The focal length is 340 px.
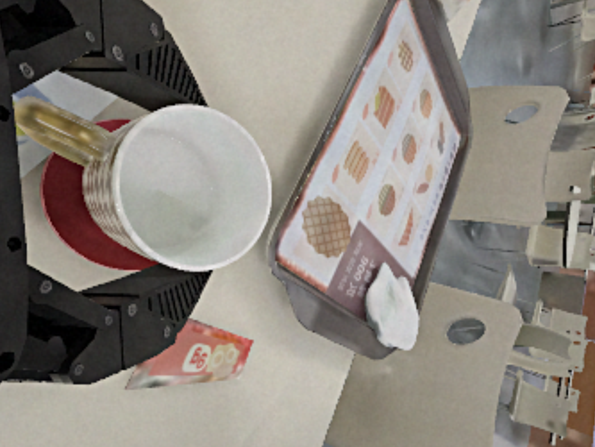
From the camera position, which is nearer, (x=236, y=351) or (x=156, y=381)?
(x=156, y=381)

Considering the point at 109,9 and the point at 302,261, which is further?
the point at 302,261

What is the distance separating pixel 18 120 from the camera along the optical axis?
0.479 feet

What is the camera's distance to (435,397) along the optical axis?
55.7 cm

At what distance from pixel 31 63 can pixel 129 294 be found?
7.8 cm

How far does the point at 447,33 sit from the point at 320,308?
16.49 inches

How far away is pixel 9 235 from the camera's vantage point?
7.5 cm

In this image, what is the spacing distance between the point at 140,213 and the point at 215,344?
0.368 feet

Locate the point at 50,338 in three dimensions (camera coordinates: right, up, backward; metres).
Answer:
(-0.064, -0.034, -0.106)

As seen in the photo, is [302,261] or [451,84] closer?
[302,261]

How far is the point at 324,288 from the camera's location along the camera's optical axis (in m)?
0.34

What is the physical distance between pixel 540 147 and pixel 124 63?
2.606 ft

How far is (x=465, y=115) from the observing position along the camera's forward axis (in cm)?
52.5

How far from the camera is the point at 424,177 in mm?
467

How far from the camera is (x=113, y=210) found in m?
0.15

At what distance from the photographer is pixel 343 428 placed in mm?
643

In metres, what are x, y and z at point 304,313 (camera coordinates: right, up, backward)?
(0.017, -0.084, -0.299)
